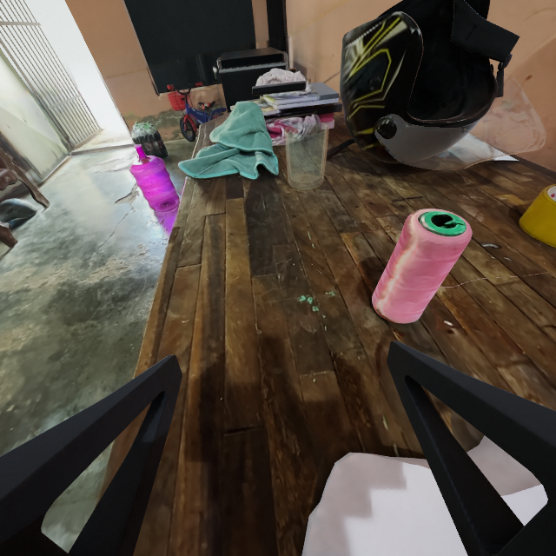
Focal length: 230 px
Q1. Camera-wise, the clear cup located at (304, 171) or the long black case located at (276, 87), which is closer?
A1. It looks like the clear cup is nearer.

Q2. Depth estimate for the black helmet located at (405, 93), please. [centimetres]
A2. About 32.8 cm from the camera.

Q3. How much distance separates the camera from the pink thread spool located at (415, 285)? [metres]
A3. Close to 0.195 m.

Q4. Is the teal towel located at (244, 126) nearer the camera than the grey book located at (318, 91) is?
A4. Yes.

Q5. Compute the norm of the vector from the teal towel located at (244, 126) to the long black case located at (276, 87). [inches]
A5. approx 8.5 in

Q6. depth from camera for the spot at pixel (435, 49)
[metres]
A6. About 0.429 m from the camera.

